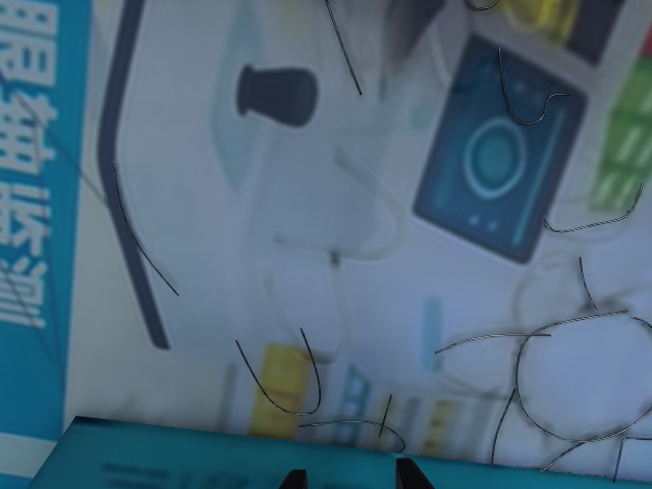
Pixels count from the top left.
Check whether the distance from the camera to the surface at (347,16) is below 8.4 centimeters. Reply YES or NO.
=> NO
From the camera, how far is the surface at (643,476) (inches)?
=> 8.3 inches
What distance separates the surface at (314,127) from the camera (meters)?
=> 0.170 meters
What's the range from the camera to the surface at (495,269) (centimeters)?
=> 18.4 centimeters
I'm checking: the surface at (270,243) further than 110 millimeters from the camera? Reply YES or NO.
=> YES
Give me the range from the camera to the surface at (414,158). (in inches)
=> 6.8 inches
